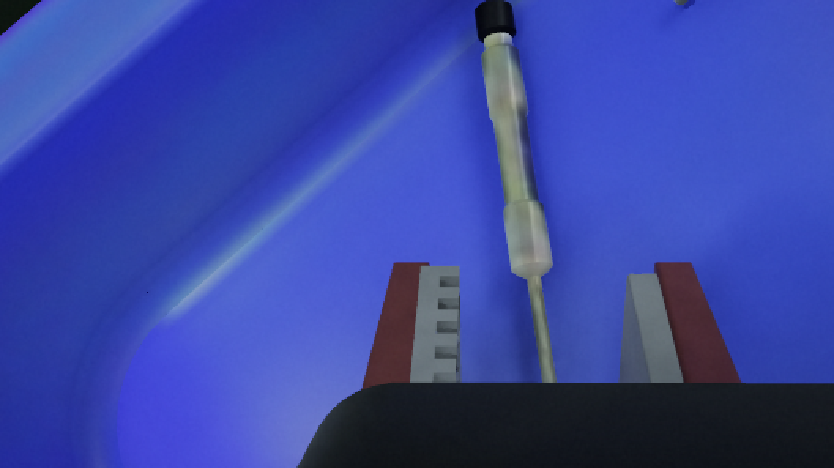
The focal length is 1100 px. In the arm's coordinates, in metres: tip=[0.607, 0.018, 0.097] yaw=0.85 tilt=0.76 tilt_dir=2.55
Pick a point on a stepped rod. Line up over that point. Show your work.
Stepped rod: at (495, 32)
Going straight down, the gripper lands at: (560, 375)
Offset right in the picture ≈ -0.009 m
Offset up in the picture ≈ 0.051 m
Picture right, in the arm's axes = (cos(yaw), sin(yaw)) = (cos(0.85), sin(0.85)) = (0.660, 0.751)
Picture up, in the arm's axes = (-sin(yaw), cos(yaw)) = (-0.751, 0.660)
Move = offset right × picture right + offset up × picture up = -0.009 × (0.660, 0.751) + 0.051 × (-0.751, 0.660) = (-0.044, 0.027) m
New position = tip + move = (0.607, 0.018) + (-0.044, 0.027) = (0.563, 0.045) m
Distance to move = √((-0.044)² + 0.027²) = 0.052 m
Lined up before moving (within 0.02 m)? 0.052 ≥ 0.02, so no
